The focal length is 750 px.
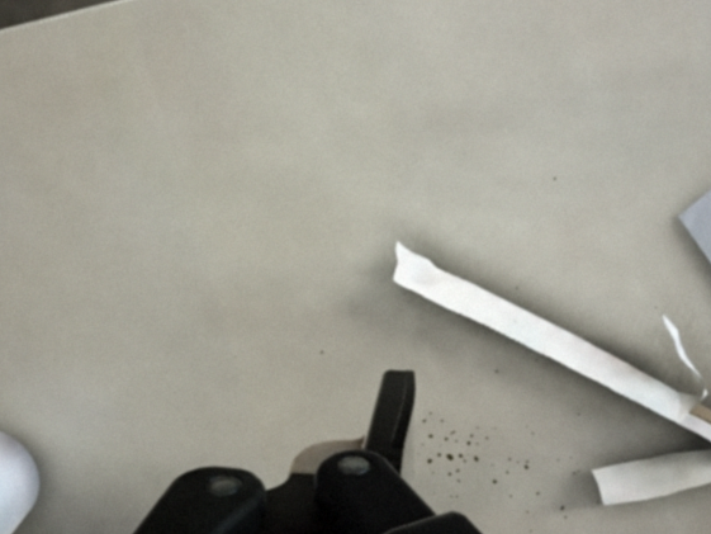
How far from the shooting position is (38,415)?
271mm

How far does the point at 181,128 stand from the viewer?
0.776 ft

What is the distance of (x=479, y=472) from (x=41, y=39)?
0.195 m

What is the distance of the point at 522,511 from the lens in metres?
0.255

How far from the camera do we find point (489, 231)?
0.757ft

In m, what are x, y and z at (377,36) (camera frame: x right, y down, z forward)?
(0.007, -0.069, 0.220)

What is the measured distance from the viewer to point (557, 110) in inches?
8.58

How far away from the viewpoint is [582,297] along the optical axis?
23.2 cm

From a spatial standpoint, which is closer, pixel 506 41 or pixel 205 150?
pixel 506 41

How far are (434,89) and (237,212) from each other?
73 millimetres

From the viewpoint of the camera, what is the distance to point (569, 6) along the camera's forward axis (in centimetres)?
20.9

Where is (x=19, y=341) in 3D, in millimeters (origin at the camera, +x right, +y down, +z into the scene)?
(-109, 24, 264)

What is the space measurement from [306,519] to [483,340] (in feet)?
0.450

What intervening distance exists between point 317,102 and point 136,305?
3.53 inches

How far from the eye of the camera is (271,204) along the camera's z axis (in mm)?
239

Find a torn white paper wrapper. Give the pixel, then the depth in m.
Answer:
(622, 475), 0.238 m

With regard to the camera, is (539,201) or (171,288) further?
(171,288)
